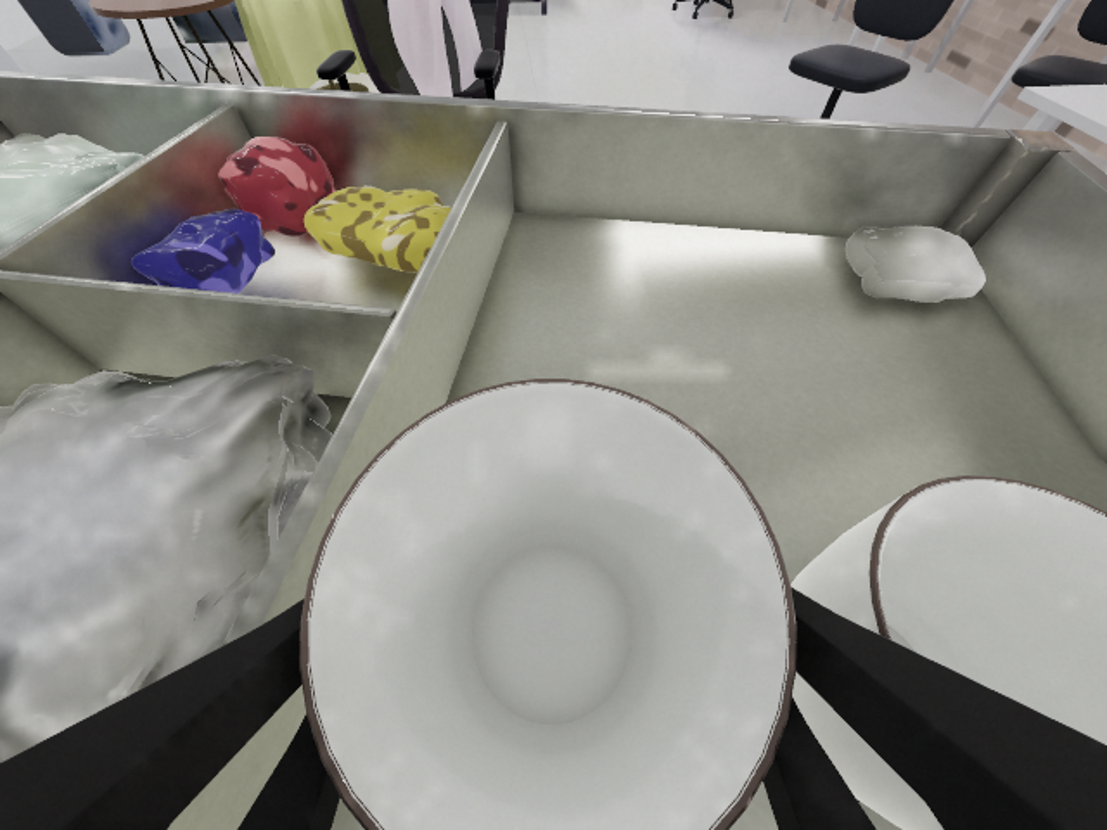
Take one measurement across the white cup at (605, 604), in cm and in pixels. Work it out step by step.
True size ≈ 7.8 cm
Opposite edges: (304, 604), (793, 604)
Apparent size = 793 − 304 = 489 px
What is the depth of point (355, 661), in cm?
7.3
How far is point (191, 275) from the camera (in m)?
0.237
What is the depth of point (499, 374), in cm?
23.1
